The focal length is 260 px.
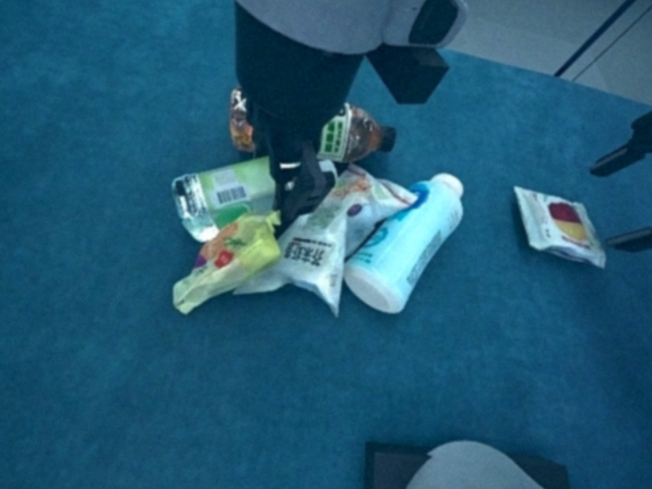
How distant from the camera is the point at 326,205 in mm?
258

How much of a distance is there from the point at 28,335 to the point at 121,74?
326 mm

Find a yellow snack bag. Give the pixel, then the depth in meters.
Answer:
(240, 254), 0.191 meters

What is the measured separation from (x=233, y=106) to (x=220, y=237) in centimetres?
14.7

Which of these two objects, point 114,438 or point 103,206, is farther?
point 103,206

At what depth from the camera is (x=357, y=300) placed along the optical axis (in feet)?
0.898

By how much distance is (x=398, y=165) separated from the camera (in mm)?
354

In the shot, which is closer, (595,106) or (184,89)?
(184,89)

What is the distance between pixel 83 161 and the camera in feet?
0.950

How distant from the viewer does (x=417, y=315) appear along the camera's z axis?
27.7 cm

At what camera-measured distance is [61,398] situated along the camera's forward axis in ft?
0.685

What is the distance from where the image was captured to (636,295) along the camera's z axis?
0.329 meters

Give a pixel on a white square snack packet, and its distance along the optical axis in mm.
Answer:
(549, 220), 316 mm

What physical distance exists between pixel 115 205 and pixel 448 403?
1.300 feet

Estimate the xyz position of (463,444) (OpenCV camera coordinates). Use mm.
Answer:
(115, 168, 212)

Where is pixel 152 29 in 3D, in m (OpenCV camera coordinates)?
(-0.256, -0.317, 0.385)

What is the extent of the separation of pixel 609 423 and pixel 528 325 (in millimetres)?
116

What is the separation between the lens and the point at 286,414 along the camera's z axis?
0.741 feet

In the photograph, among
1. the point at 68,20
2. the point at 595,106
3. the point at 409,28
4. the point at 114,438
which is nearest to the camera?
the point at 409,28
